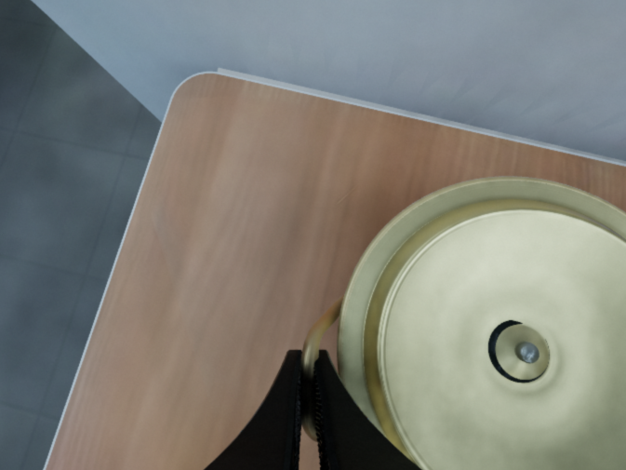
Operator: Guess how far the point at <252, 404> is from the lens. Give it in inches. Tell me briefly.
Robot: The point at <252, 404> has a depth from the camera of 8.3 in.
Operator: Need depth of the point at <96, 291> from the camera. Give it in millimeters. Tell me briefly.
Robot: The point at <96, 291> has a depth from the camera of 949 mm.
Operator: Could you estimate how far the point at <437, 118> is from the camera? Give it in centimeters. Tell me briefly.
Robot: The point at <437, 118> has a depth from the camera of 23.7 cm.
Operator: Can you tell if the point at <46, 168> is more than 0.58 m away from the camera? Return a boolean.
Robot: True
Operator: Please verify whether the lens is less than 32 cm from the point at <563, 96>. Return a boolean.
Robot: True
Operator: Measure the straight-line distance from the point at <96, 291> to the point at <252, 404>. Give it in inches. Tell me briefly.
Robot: distance from the point at <96, 291> to the point at <252, 404> is roughly 40.1 in
